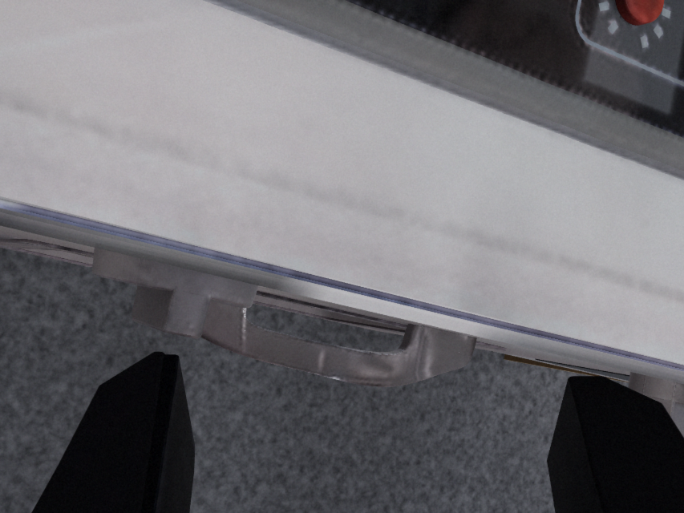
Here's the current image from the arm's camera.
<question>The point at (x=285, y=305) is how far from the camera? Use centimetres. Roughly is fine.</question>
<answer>57 cm</answer>
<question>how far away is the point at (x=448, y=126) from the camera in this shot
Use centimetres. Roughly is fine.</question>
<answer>20 cm</answer>
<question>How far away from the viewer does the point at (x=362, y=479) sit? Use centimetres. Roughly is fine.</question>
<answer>92 cm</answer>
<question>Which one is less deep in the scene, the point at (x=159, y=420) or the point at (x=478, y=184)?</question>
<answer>the point at (x=159, y=420)</answer>
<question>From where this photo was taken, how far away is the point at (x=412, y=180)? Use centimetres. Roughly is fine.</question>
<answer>19 cm</answer>
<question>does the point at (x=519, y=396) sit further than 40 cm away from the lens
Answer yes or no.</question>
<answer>yes</answer>
